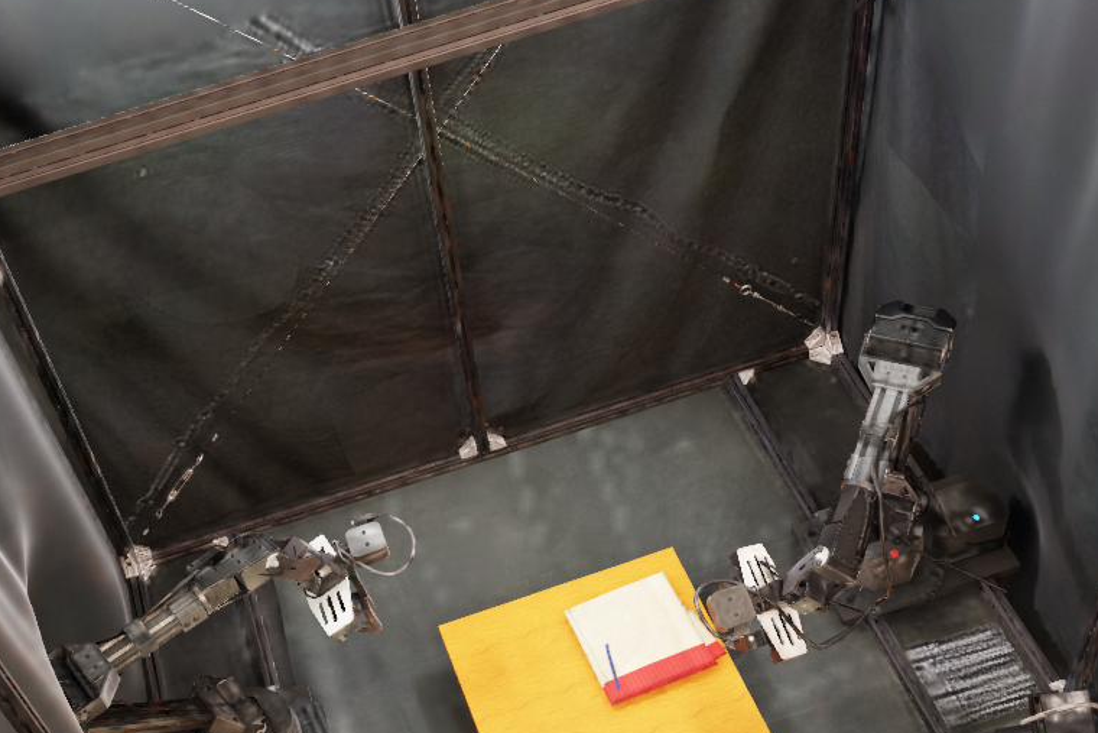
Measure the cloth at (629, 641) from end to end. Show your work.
True span ≈ 16.6 cm
Edge pixels: (588, 659), (696, 614)
Span in pixels = √((696 − 588)² + (659 − 614)²) = 117 px
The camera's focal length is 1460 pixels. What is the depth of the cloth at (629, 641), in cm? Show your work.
Distance from the camera = focal length × true span / span in pixels = 1460 × 16.6 / 117 = 207.1 cm
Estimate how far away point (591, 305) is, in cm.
225.1
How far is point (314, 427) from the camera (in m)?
2.265
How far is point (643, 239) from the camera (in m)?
2.170
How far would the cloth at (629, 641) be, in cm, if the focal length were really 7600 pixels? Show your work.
Distance from the camera = focal length × true span / span in pixels = 7600 × 16.6 / 117 = 1078.3 cm
